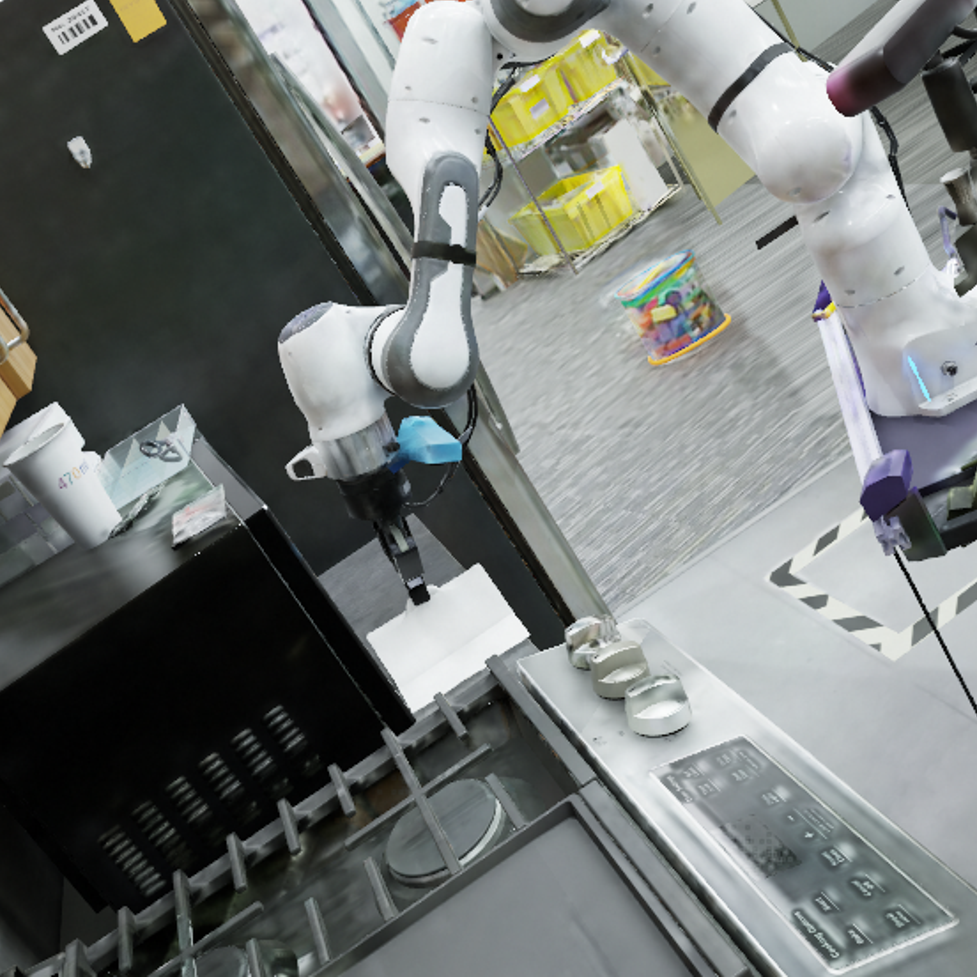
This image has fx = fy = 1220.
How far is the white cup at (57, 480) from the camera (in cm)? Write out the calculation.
True size ≈ 15.1 cm
Edges: (30, 439), (99, 543)
Apparent size = √((99 - 30)² + (543 - 439)²) = 125 px
Depth = focal length · true size / apparent size = 1220 · 15.1 / 125 = 147.4 cm
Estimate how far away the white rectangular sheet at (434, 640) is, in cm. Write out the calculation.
True size ≈ 15.6 cm
Edges: (389, 670), (502, 596)
Apparent size = √((502 - 389)² + (670 - 596)²) = 135 px
Depth = focal length · true size / apparent size = 1220 · 15.6 / 135 = 141.0 cm
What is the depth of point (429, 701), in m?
1.338
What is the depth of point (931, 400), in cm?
136.0
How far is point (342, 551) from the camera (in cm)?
185.9
